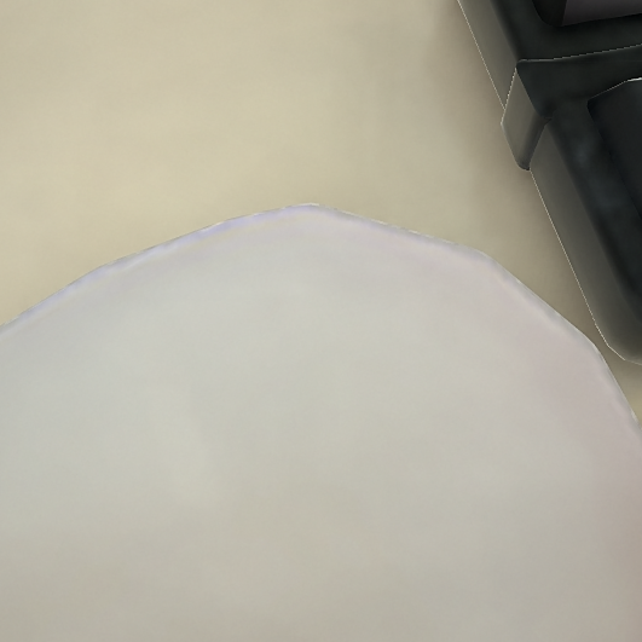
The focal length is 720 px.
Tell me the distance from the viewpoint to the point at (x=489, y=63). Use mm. 161 millimeters
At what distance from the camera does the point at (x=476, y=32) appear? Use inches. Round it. 6 inches
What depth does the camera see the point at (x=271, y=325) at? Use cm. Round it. 6 centimeters
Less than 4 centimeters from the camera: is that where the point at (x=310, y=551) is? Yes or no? no
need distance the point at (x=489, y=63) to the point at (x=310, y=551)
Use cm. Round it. 14 centimeters
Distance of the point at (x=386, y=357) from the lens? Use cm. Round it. 6 centimeters
